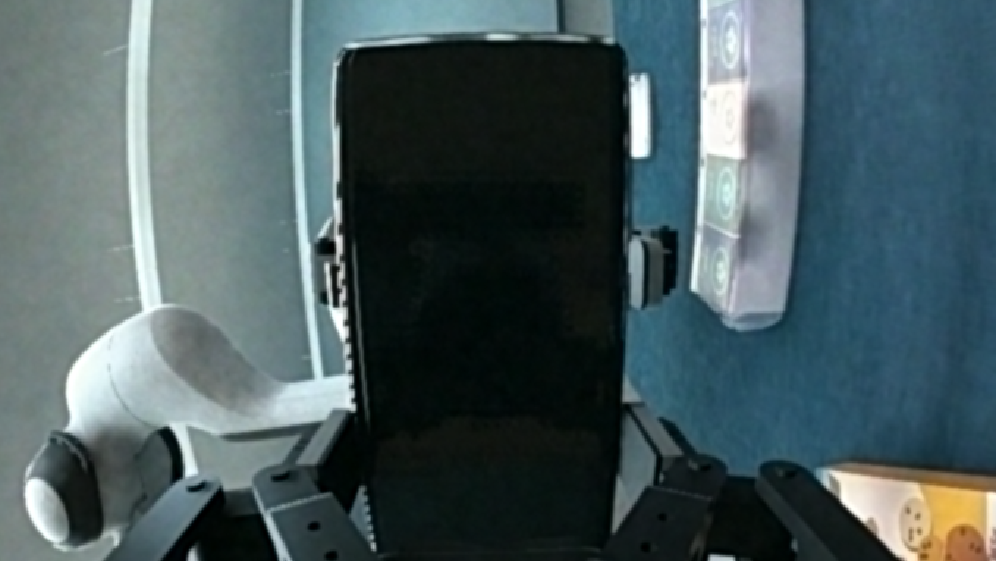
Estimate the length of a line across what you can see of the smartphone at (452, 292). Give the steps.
Physical span ≈ 7.3 cm
Opposite edges: (340, 296), (630, 288)
Span in pixels = √((630 - 340)² + (296 - 288)²) = 290 px
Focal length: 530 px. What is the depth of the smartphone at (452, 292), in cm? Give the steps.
Depth = focal length × physical span / span in pixels = 530 × 7.3 / 290 = 13.3 cm
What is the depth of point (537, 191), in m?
0.123
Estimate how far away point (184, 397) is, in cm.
39.2
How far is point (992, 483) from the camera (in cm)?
15.1
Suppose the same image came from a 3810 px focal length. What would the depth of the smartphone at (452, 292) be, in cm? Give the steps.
Depth = focal length × physical span / span in pixels = 3810 × 7.3 / 290 = 95.9 cm
